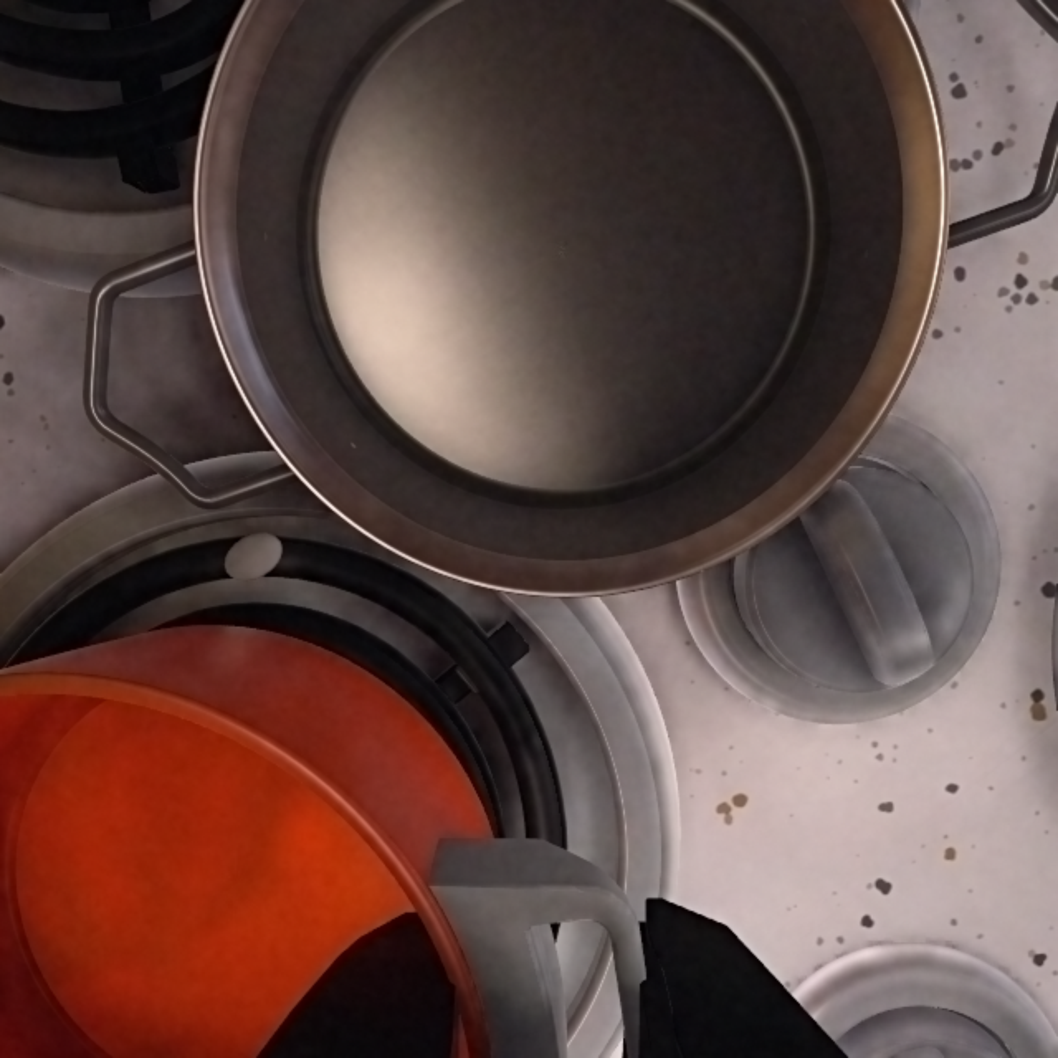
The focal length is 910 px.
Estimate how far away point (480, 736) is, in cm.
15.5
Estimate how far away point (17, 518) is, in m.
0.164
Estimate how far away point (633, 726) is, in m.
0.149
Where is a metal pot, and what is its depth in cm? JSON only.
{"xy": [577, 400], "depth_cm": 15.4}
